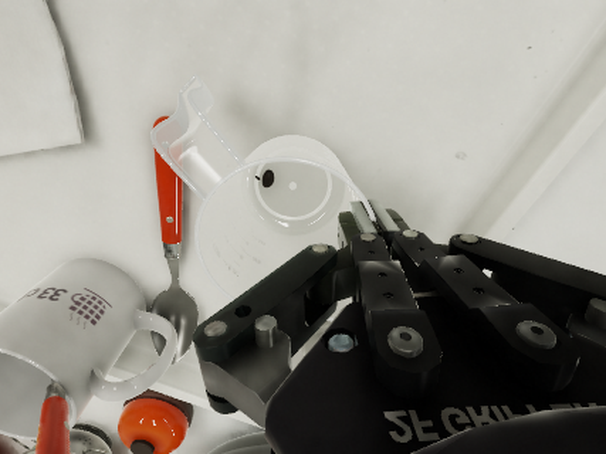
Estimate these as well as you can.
Of the red handled utensil at (54, 412) and the white mug at (58, 314), the more distant from the viewpoint is the white mug.
The camera sees the clear plastic container at (284, 216) at a depth of 23.3 centimeters.
Comparing the spot at pixel (301, 101) with the spot at pixel (294, 358), the object at greater depth is the spot at pixel (294, 358).
The photo places the spot at pixel (314, 78) at a depth of 19.7 centimeters.
